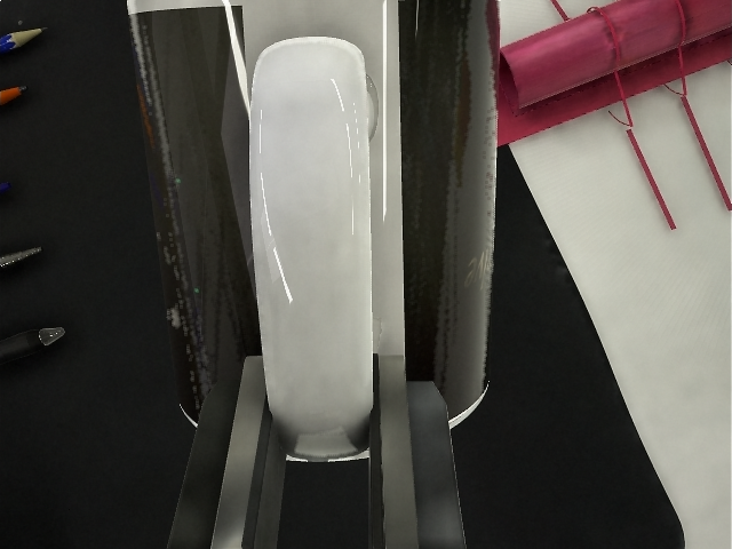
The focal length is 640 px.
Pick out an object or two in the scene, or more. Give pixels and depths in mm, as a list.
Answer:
- pencil [9, 45]: 328 mm

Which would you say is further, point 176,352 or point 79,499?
point 79,499

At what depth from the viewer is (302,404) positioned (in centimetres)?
9.9

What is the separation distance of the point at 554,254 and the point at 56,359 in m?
0.226

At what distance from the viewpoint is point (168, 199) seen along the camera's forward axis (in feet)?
0.454

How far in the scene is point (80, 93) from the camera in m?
0.321

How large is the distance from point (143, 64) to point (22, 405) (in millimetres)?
215

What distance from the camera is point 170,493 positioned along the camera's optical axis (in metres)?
0.267

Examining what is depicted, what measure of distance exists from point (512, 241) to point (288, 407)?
7.39 inches

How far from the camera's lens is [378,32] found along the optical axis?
117 millimetres

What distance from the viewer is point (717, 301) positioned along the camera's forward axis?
0.828ft

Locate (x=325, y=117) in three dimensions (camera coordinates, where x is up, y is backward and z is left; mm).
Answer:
(22, -87, 6)

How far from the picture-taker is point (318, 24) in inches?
4.51

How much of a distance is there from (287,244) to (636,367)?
0.675 ft

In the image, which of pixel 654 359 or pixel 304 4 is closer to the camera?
pixel 304 4

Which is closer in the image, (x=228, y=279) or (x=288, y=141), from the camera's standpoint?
(x=288, y=141)

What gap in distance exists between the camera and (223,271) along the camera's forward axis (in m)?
0.134

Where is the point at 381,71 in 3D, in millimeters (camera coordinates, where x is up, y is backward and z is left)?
(38, -119, -3)
